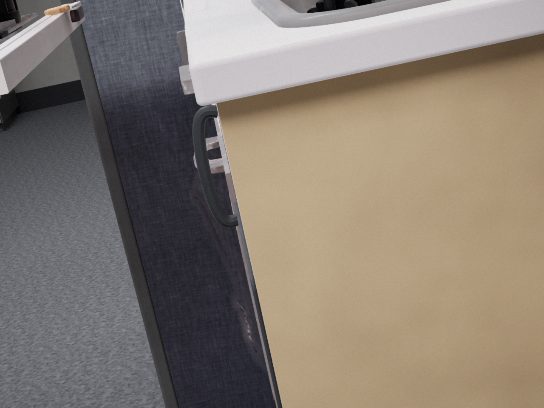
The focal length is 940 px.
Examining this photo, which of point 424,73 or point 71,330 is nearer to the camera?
point 424,73

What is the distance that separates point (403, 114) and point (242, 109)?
7.5cm

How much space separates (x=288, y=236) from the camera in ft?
1.461

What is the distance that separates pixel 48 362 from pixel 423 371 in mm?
1355

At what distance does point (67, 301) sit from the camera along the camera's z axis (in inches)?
78.84

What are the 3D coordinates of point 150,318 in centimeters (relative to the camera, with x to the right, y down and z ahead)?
(-16.0, 15.1, 123.8)

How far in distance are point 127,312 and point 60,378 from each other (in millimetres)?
260

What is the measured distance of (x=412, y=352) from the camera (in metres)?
0.469

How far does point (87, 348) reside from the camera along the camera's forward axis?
1.746 metres

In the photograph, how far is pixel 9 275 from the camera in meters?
2.244

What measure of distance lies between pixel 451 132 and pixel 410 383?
129 millimetres

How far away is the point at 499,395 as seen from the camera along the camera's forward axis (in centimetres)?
48.1

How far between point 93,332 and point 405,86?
1473mm

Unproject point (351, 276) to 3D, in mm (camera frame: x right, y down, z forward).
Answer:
(39, 35, 454)

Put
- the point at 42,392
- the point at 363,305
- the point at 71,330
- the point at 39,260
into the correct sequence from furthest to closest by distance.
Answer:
the point at 39,260 → the point at 71,330 → the point at 42,392 → the point at 363,305

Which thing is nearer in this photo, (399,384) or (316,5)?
(399,384)

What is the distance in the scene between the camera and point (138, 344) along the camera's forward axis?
5.634 ft

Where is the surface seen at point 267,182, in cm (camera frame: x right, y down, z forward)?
(-0.2, -1.0, 43.7)

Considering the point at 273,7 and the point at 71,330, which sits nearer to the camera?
the point at 273,7

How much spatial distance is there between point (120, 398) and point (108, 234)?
91.9 centimetres

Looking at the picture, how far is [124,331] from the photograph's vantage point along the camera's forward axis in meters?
1.786

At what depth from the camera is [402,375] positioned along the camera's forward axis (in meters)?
0.472

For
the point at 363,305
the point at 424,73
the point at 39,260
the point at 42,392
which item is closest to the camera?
the point at 424,73
